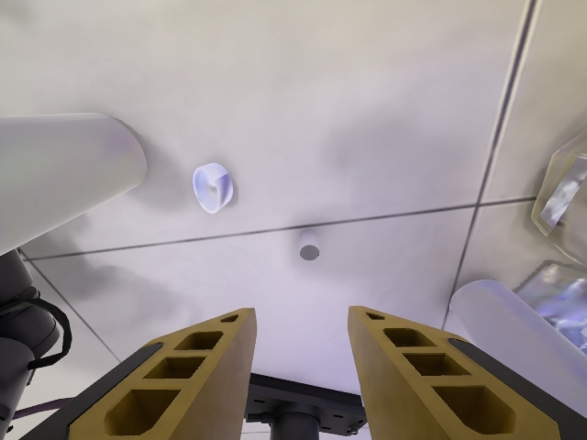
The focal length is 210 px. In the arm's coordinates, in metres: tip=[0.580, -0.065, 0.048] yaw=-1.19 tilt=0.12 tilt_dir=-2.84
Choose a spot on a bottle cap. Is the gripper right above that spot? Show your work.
Bottle cap: pixel (209, 181)
Going straight down, the gripper lands at: (299, 218)
Gap right in the picture ~ -0.067 m
Gap up in the picture ~ 0.033 m
Picture right, in the arm's axes = (cos(yaw), sin(yaw)) = (cos(-1.19), sin(-1.19)) = (0.372, -0.928)
Picture up, in the arm's axes = (-sin(yaw), cos(yaw)) = (0.928, 0.372)
Move = gap right * picture right + gap up * picture up = -0.067 * (0.372, -0.928) + 0.033 * (0.928, 0.372) = (0.006, 0.074) m
New position = tip + move = (0.580, -0.065) + (0.006, 0.074) = (0.586, 0.009) m
Distance to move = sqrt(0.006**2 + 0.074**2) = 0.074 m
Lined up (within 0.02 m)? 0.074 >= 0.02, so no
